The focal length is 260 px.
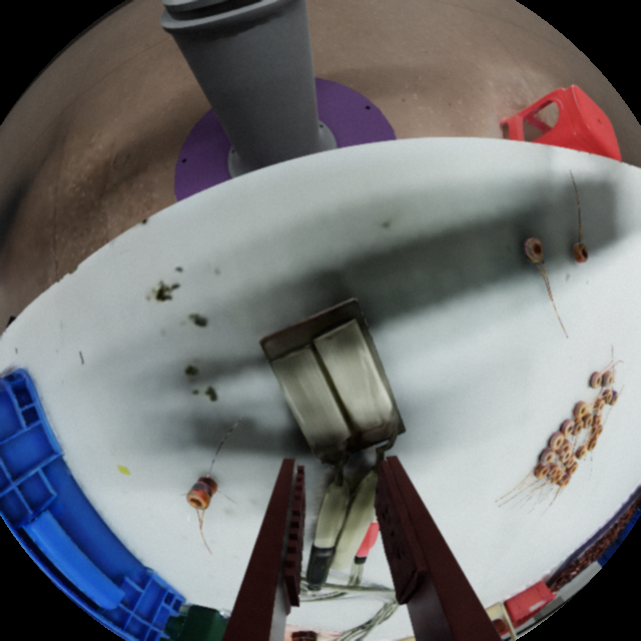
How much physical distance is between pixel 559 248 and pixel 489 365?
0.294 feet

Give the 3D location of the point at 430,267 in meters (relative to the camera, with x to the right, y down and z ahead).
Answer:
(0.050, -0.024, 0.109)

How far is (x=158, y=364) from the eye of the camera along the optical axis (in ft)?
0.375

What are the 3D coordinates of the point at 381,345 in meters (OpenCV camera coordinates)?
(0.027, 0.011, 0.112)

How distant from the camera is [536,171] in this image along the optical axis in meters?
0.101

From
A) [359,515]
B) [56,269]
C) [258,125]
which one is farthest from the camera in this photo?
[56,269]

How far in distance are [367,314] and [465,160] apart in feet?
0.324

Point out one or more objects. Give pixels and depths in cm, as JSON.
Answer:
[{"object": "blue crate", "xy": [43, 416], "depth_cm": 11.5}, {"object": "rectangular block", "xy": [324, 388], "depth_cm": 10.1}, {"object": "beige test clip", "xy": [336, 517], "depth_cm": 9.8}, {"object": "copper ring coil", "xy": [530, 248], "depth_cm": 10.0}]

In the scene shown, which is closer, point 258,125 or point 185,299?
point 185,299

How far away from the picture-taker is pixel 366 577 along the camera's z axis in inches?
5.21

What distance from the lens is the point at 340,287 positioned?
0.361 feet

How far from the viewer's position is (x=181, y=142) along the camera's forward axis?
0.775 meters

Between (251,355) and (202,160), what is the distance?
619 mm

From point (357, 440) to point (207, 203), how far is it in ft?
0.425

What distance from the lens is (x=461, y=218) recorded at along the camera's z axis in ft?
0.348

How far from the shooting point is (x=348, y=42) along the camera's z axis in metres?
0.710

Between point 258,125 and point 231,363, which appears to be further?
point 258,125

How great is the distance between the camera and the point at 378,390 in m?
0.099
